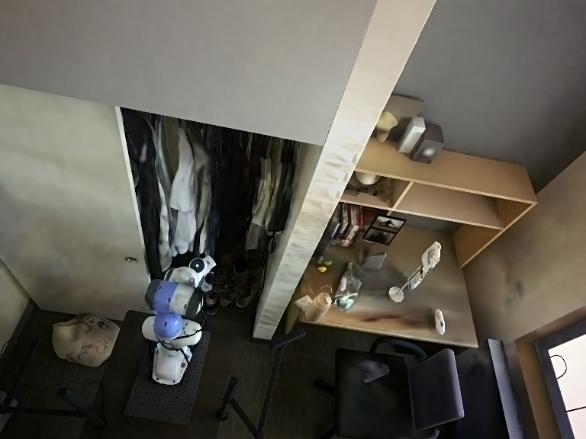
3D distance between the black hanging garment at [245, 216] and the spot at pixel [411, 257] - 1.29 meters
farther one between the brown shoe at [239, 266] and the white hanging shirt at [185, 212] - the brown shoe
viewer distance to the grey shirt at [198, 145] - 1.84 meters
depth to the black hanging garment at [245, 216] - 2.06 meters
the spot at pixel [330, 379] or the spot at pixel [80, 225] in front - the spot at pixel [80, 225]
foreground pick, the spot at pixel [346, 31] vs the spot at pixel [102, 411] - the spot at pixel [346, 31]
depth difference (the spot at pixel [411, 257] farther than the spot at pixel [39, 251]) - 0.64 meters
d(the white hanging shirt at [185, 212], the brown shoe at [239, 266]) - 0.77 meters
